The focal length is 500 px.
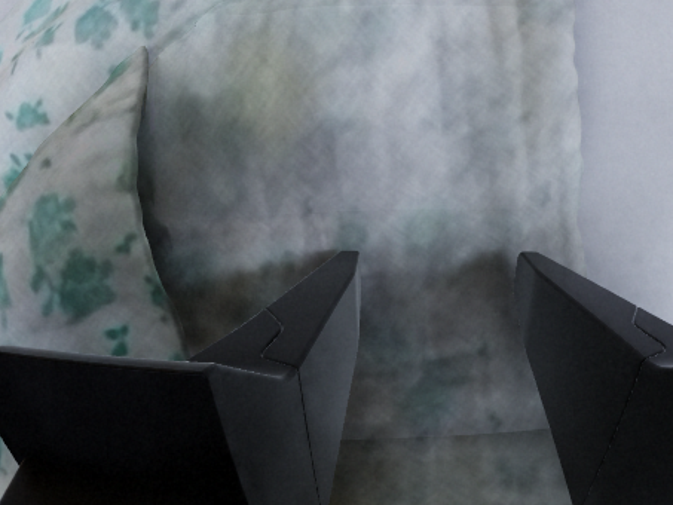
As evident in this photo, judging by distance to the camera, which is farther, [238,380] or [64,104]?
[64,104]

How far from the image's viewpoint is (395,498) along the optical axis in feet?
0.341

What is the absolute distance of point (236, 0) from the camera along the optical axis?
0.404ft

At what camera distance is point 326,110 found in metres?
0.109

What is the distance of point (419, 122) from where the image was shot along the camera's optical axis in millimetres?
108

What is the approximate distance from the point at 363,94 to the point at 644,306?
91mm

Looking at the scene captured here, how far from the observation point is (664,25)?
12.3cm

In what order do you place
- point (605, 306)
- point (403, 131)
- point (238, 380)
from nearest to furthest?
point (238, 380)
point (605, 306)
point (403, 131)

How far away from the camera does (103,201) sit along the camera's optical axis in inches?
3.83

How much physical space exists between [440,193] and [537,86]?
0.039 m

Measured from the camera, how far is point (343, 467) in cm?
11.3

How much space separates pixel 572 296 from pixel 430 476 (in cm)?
5.8

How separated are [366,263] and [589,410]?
0.191 ft

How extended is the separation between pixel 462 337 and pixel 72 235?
0.293 feet

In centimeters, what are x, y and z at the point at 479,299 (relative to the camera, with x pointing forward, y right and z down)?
(11.1, 3.3, 1.1)

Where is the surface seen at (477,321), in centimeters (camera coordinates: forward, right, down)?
(11.2, 3.3, 1.6)

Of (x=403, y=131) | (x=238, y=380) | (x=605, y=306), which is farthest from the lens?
(x=403, y=131)

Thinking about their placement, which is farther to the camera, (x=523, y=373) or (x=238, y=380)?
(x=523, y=373)

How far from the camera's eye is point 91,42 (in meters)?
0.115

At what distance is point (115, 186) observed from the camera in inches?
3.88

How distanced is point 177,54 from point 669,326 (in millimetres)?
122

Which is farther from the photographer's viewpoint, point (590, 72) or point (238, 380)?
point (590, 72)

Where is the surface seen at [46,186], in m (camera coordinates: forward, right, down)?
(0.098, -0.065, -0.014)
